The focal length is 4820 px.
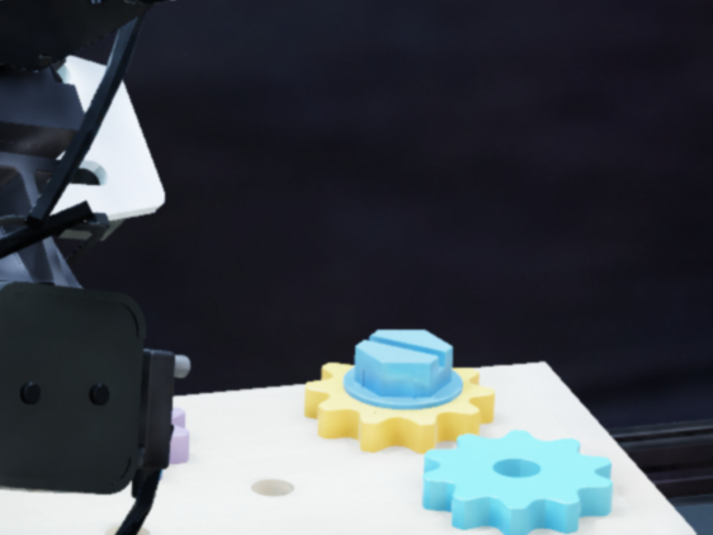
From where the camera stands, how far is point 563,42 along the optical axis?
5.230 feet

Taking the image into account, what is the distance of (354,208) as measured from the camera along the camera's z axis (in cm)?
159.4

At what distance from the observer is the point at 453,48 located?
1.583 m

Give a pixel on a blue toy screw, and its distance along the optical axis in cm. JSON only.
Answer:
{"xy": [406, 374], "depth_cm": 135.3}

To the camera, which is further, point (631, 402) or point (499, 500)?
point (631, 402)

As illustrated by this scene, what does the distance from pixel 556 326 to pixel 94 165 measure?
0.457 metres

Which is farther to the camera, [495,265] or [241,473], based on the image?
[495,265]

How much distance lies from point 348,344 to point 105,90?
0.479 m

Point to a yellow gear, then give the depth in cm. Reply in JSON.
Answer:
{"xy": [319, 399], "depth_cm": 136.5}

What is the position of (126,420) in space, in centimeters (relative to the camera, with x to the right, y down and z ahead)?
(-5.3, 3.6, 112.1)

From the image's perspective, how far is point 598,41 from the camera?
1.598m

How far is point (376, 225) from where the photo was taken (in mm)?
1598

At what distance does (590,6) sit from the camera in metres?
1.592

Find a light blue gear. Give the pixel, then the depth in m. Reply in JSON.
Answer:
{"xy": [485, 483], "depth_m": 1.306}

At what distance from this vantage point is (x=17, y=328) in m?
1.099

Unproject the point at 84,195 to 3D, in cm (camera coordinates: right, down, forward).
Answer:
(-6.7, -1.8, 118.6)

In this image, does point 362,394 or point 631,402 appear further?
point 631,402

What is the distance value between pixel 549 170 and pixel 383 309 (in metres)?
0.072

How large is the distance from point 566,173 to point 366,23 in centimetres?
9.2

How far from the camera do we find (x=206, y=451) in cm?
134.4
